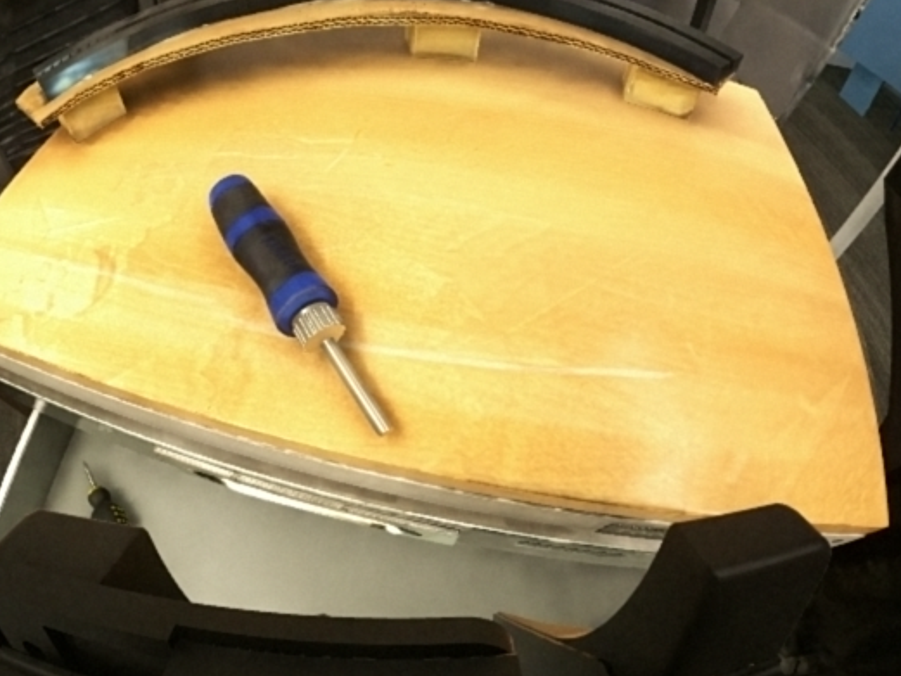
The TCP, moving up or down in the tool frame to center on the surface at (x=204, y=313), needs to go 0.068 m up.
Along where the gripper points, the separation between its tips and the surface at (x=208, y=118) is 0.290 m.
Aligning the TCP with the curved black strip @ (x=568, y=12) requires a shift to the right.
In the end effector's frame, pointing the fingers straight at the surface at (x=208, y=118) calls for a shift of 0.168 m left and 0.202 m up.
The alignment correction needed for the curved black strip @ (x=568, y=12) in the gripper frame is 0.132 m right and 0.293 m up.
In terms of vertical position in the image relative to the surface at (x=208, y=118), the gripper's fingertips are further down.
